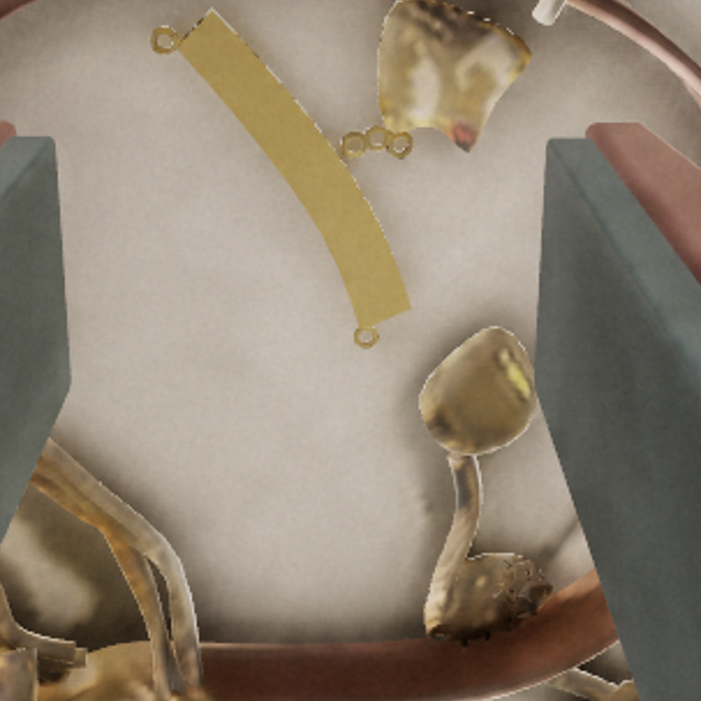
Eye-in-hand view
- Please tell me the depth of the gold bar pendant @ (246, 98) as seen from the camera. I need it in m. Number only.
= 0.157
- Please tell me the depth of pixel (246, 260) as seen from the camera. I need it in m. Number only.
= 0.169
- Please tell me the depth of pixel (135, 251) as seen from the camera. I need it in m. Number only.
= 0.166
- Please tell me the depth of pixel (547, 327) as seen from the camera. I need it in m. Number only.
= 0.105
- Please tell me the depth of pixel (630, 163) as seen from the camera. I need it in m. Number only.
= 0.094
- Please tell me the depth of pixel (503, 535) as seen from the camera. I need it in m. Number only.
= 0.193
